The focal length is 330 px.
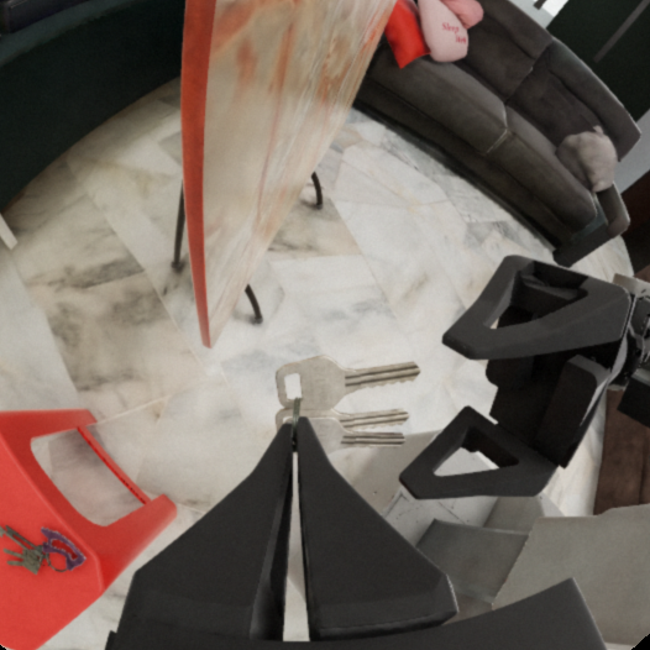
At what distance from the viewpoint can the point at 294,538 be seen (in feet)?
2.415

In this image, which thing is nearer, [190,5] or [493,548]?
[190,5]

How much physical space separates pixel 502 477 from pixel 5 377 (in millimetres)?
1020

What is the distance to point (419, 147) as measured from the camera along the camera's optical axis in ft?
5.055

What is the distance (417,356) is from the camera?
1.057 m

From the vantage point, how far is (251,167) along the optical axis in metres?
0.310

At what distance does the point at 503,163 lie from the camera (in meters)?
1.354

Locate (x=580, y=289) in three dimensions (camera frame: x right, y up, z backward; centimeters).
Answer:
(10.0, 1.0, -10.4)

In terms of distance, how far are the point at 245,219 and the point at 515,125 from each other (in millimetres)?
1630

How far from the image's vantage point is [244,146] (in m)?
0.256

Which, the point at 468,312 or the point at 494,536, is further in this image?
the point at 494,536

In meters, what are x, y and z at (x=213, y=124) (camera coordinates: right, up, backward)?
(-0.074, 0.129, -0.180)

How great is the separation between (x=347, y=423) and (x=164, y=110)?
144.7cm

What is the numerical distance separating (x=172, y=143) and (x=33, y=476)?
1.145 meters

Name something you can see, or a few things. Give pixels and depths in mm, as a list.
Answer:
- silver keys (323, 388): 114 mm
- pink cushion (434, 24): 970 mm
- folding table (277, 120): 305 mm
- red plastic stool (4, 459): 247 mm

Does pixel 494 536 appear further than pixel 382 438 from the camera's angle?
Yes

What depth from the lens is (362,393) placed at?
94.4 cm

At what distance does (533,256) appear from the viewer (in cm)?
158.0
